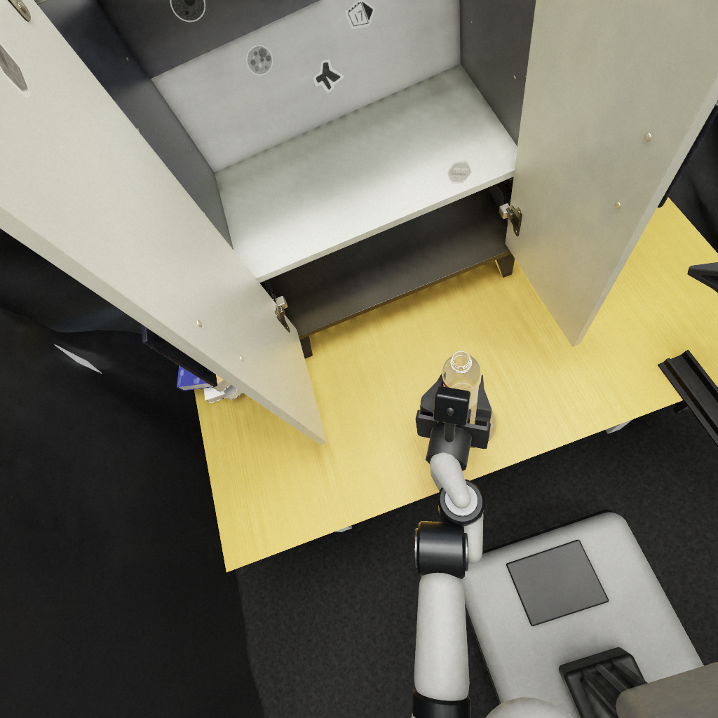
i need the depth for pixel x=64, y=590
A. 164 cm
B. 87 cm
B. 87 cm
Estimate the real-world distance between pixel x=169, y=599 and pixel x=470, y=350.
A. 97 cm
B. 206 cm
A. 97 cm
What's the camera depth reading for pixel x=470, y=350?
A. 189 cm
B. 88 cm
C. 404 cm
B. 88 cm
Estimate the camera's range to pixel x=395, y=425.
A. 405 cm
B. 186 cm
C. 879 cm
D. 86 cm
D. 86 cm
